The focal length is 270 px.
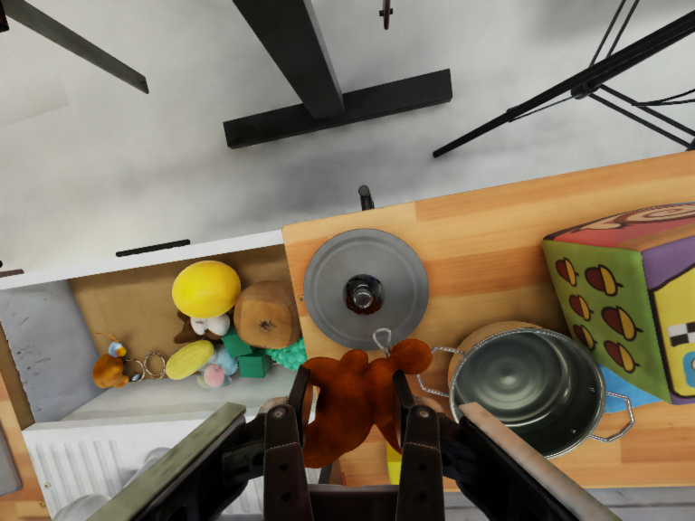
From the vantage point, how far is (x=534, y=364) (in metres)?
0.206

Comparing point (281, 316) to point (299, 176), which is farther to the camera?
point (299, 176)

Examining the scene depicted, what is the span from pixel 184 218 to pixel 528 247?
917 mm

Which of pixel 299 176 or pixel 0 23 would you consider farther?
pixel 299 176

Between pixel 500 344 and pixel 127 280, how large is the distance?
16.43 inches

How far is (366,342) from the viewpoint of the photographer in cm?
21.6

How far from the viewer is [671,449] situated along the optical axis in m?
0.205

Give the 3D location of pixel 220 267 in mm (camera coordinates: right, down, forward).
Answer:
(-136, 7, 290)

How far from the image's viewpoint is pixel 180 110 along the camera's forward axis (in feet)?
2.599

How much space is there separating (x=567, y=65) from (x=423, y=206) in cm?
79.4

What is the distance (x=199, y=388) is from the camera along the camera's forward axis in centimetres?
33.7

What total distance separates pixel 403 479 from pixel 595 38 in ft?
3.283

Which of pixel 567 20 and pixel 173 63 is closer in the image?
pixel 567 20

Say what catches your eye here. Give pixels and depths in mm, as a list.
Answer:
- light stand (652,43): 373 mm
- gray lid (393,298): 202 mm
- yellow round toy (205,278): 274 mm
- small steel pot (543,376): 207 mm
- orange brown plush animal (347,409): 134 mm

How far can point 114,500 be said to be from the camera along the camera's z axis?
7.1cm

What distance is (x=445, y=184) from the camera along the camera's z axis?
0.734m

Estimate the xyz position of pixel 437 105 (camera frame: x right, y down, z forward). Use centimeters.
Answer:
(23.5, -40.5, 70.7)

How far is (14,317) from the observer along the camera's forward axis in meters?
0.292
